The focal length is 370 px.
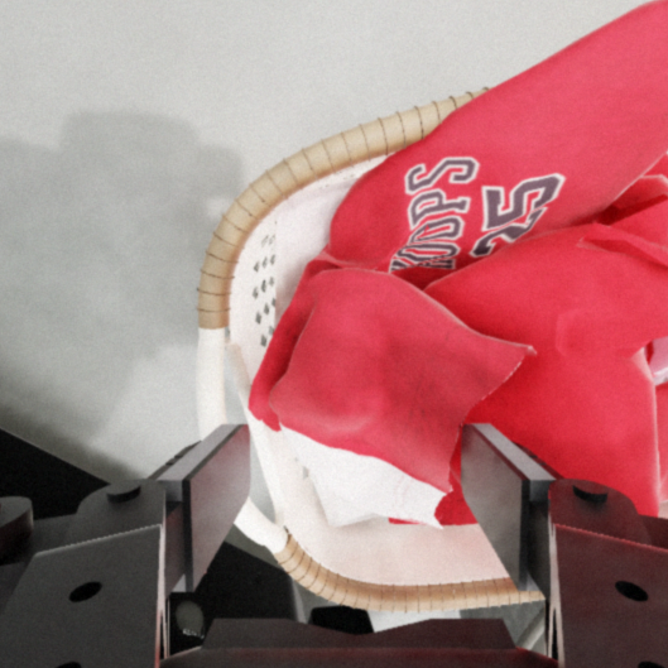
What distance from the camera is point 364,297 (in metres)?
0.117

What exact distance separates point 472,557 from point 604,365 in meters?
0.159

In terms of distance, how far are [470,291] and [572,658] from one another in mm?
101

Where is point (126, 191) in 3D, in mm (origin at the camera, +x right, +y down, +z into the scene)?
(-131, -92, 242)

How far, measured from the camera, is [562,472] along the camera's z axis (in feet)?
0.325

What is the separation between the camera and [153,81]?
23.0 centimetres

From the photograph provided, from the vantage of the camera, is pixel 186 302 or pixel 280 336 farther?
pixel 186 302

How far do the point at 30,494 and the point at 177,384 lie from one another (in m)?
0.100

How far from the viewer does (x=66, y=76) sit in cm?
22.0

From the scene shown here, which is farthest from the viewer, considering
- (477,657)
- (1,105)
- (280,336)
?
(1,105)

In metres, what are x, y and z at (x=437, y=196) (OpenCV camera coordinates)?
(0.038, -0.049, 0.127)

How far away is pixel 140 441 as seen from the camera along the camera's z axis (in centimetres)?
28.8

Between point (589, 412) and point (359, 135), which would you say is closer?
point (589, 412)

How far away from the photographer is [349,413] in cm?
12.3

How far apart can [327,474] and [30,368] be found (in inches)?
8.73

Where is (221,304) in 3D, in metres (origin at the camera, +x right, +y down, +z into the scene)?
(-0.041, -0.011, 0.139)

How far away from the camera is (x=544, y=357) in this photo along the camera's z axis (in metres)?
0.105

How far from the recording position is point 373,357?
119 millimetres

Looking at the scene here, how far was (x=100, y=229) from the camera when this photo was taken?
0.245 m

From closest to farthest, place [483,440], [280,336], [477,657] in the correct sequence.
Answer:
1. [477,657]
2. [483,440]
3. [280,336]

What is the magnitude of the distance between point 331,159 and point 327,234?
5.7 centimetres

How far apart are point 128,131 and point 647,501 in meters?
0.303

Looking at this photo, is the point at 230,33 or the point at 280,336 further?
the point at 230,33
